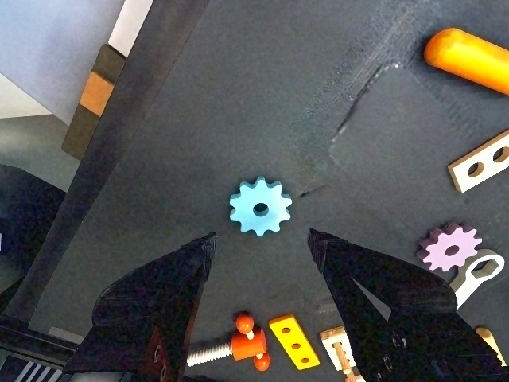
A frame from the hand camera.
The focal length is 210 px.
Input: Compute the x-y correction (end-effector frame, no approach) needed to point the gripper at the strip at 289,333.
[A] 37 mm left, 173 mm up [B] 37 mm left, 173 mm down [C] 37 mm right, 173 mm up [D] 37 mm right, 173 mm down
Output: D
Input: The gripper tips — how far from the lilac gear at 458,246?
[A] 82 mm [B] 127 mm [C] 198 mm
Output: C
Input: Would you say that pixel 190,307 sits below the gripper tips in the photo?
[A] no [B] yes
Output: B
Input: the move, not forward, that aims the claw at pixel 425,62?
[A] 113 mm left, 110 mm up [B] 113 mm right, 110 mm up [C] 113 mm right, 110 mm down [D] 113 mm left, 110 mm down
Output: B
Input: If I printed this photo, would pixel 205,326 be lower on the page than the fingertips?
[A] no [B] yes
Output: B
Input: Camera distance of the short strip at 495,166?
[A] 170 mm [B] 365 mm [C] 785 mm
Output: A
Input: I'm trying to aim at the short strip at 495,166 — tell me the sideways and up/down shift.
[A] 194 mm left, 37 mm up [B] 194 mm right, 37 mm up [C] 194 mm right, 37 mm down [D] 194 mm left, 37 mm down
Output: B
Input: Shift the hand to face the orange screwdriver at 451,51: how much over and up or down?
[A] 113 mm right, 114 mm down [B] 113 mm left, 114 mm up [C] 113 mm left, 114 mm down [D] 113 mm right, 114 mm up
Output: D
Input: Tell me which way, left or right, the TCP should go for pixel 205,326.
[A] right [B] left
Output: B
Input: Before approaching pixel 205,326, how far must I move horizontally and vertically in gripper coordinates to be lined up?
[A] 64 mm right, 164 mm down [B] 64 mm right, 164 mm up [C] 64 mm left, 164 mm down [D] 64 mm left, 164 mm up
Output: C
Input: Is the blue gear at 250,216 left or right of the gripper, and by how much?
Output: 8 mm left.
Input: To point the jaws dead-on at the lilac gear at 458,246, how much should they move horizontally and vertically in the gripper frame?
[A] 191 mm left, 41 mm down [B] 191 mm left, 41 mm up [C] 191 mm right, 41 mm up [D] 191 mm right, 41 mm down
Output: D
